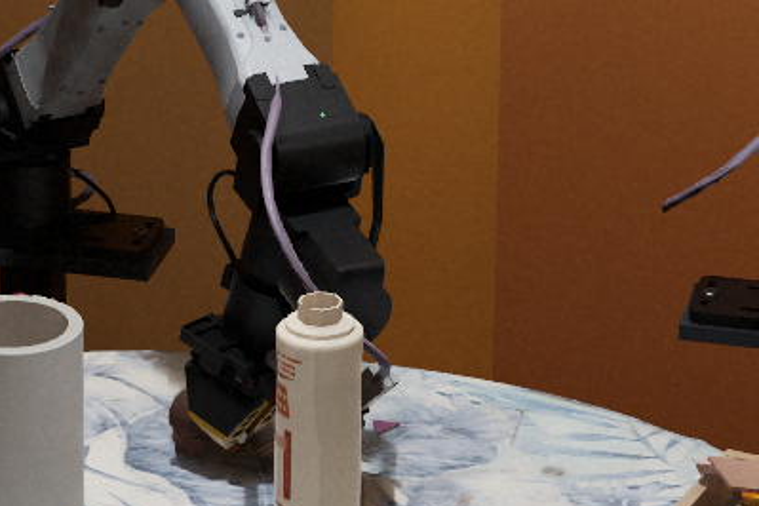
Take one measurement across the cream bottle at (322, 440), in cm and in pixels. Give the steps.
Actual size ≈ 5.6 cm
Opposite edges: (275, 440), (360, 441)
Size in the image = √((360 − 275)² + (441 − 440)²) = 85 px
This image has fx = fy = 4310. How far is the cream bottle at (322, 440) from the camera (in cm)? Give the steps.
Distance = focal length × actual size / size in the image = 4310 × 5.6 / 85 = 284.0 cm
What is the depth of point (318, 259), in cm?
287.5
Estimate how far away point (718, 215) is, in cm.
356.2
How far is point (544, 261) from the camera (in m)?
3.646
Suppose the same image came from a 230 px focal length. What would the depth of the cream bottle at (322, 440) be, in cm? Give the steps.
Distance = focal length × actual size / size in the image = 230 × 5.6 / 85 = 15.2 cm
